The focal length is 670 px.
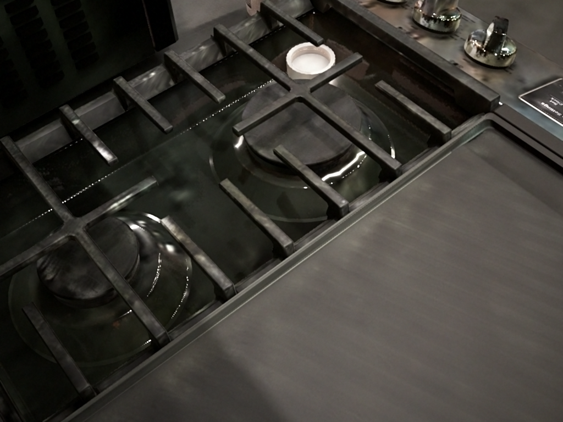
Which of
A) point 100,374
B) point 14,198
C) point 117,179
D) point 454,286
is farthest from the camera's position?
point 117,179

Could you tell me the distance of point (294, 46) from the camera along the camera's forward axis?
71.2 centimetres

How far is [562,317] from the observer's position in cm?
45.7

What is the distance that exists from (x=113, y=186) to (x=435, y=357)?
0.340m

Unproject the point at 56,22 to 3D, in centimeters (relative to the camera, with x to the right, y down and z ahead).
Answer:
(-21.8, -18.3, 64.8)

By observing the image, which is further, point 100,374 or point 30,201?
point 30,201

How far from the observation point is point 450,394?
1.406 feet

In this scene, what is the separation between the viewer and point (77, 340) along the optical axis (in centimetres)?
51.9

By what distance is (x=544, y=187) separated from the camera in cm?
52.9

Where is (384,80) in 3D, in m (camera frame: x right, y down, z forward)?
(0.103, -0.131, 0.673)

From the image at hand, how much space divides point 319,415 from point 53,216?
1.057 ft

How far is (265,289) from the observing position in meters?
0.481

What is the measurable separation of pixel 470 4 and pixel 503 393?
1976 mm

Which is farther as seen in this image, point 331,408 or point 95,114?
point 95,114

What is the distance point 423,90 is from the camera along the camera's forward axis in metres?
0.642

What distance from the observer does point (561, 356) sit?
1.445ft

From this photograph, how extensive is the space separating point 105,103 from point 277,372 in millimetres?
315
